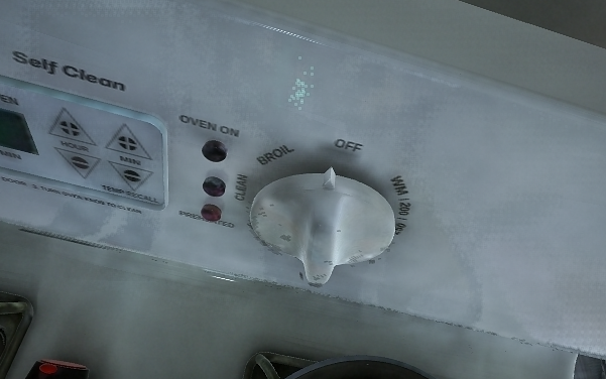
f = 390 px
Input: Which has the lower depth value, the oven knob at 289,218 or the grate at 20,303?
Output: the oven knob
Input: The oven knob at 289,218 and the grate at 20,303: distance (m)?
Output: 0.271 metres
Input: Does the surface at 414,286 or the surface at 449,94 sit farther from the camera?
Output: the surface at 414,286
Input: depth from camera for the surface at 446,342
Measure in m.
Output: 0.357 metres
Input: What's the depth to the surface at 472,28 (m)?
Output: 0.131 metres
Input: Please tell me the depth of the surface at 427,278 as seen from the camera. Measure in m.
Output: 0.189 metres
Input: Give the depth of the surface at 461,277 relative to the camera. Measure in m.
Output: 0.185 metres
